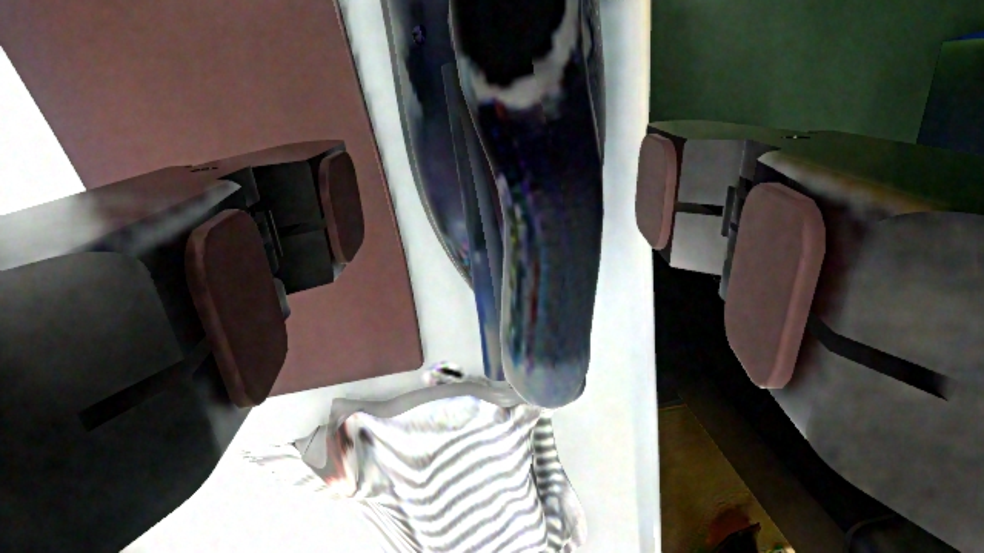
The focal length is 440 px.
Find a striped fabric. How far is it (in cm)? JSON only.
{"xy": [497, 490], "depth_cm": 29.1}
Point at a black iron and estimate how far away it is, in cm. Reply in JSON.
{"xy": [482, 111], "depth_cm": 11.5}
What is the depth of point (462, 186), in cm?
16.0
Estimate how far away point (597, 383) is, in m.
0.302
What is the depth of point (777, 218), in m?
0.062
